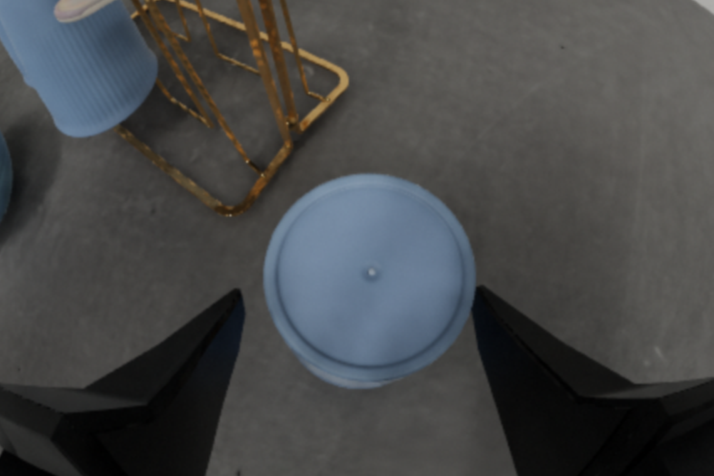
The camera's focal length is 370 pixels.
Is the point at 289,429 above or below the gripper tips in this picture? below
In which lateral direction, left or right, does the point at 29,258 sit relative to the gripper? left
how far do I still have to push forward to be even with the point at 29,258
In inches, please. 3.0 in
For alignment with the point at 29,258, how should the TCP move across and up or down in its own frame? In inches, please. left: 9.4 in and down: 1.6 in
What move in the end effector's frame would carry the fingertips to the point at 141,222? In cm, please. left: 13.7 cm, down: 2.0 cm and forward: 9.8 cm
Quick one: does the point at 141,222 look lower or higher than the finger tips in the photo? higher
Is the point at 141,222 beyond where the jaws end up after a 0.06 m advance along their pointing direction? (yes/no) yes
